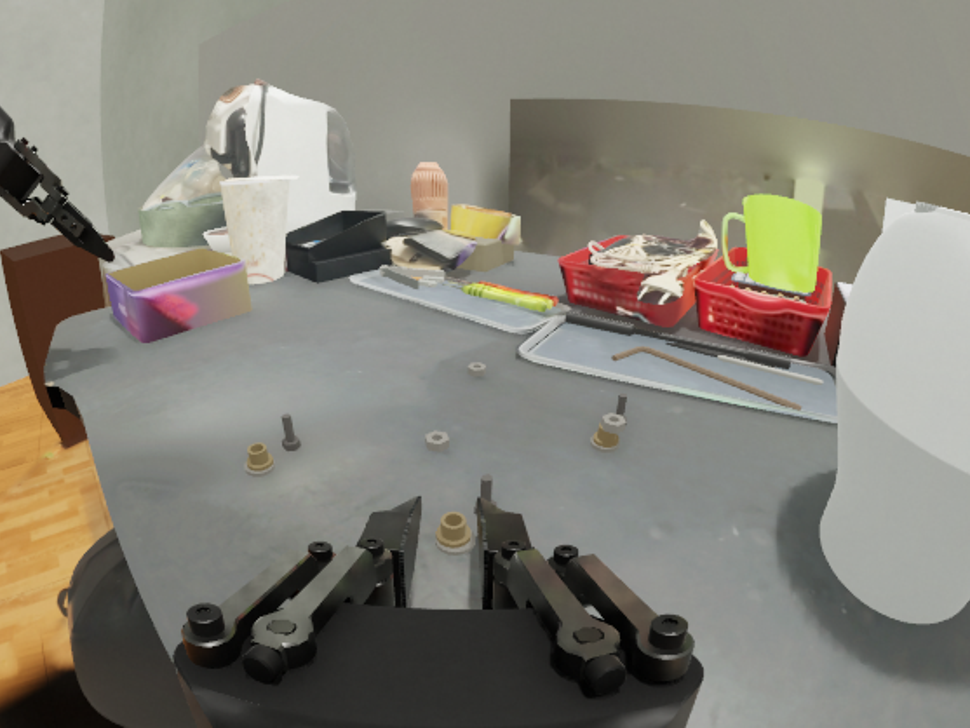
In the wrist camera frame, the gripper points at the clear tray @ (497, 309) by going up.
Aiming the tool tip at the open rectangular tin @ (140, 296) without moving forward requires 11 inches to the left and 4 inches up.
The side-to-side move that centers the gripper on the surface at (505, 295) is 2 inches to the right.
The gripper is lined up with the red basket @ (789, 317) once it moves 11 inches to the right and 3 inches up.
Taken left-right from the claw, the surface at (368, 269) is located 4 inches to the left.
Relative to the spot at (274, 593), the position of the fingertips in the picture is higher.
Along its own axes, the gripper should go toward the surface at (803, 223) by 14 inches to the right and 7 inches up.
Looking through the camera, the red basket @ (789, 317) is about 13 inches away.
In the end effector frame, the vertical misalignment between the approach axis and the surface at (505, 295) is 4 inches up.
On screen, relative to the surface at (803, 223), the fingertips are lower.
